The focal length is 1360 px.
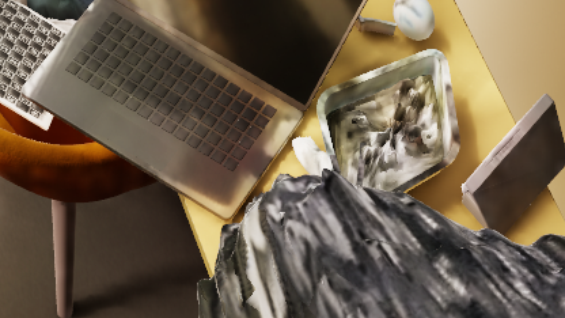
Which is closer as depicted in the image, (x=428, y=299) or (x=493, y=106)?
(x=428, y=299)

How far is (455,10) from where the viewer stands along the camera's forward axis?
1.888 metres

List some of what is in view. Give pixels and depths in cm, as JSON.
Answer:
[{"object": "thin rectangular slab", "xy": [514, 161], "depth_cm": 172.2}, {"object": "square container", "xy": [404, 131], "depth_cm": 176.0}, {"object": "laptop", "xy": [205, 63], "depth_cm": 180.8}]

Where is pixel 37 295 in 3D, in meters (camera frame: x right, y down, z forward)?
(-0.437, 0.243, 2.426)

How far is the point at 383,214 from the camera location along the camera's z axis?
1621 mm

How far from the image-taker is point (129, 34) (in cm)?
181.7

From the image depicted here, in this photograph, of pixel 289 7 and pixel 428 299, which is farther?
pixel 289 7

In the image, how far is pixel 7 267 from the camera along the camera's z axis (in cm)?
244.4

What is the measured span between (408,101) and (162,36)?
33.9 cm

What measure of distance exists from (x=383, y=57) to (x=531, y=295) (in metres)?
0.414

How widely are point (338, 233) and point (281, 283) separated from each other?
0.088m

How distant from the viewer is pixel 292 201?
1599 mm

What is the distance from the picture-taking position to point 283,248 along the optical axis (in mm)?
1583

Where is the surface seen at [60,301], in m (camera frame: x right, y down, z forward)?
(-0.387, 0.247, 2.371)

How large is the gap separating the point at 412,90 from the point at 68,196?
0.558 meters

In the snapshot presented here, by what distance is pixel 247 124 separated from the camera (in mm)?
1773

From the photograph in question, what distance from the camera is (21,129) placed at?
7.009 feet
